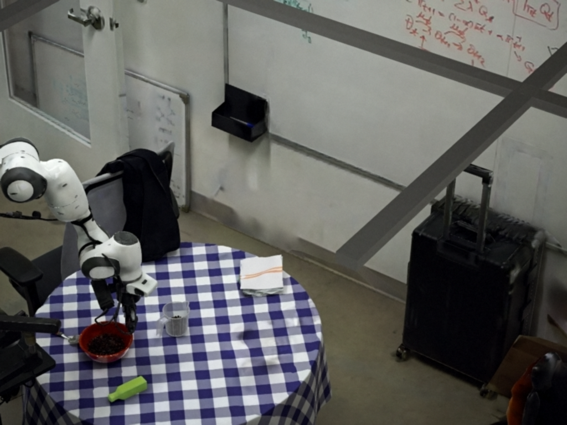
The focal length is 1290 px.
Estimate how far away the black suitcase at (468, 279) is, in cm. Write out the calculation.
True size ≈ 48.3 cm
Endpoints: (407, 270), (536, 290)
Size in the image = √((536 − 407)² + (290 − 270)²) = 131 px
Distance = focal length × true size / size in the image = 1290 × 48.3 / 131 = 475.6 cm
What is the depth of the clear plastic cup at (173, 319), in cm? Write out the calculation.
True size ≈ 10.8 cm
Endpoints: (173, 301), (173, 336)
Size in the image = 336 − 301 = 35 px
Distance = focal length × true size / size in the image = 1290 × 10.8 / 35 = 398.1 cm
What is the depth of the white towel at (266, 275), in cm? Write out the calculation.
True size ≈ 15.1 cm
Endpoints: (237, 278), (282, 274)
Size in the image = √((282 − 237)² + (278 − 274)²) = 45 px
Distance = focal length × true size / size in the image = 1290 × 15.1 / 45 = 432.9 cm
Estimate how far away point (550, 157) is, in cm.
452.4
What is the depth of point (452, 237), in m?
4.639
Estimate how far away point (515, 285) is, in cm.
458.4
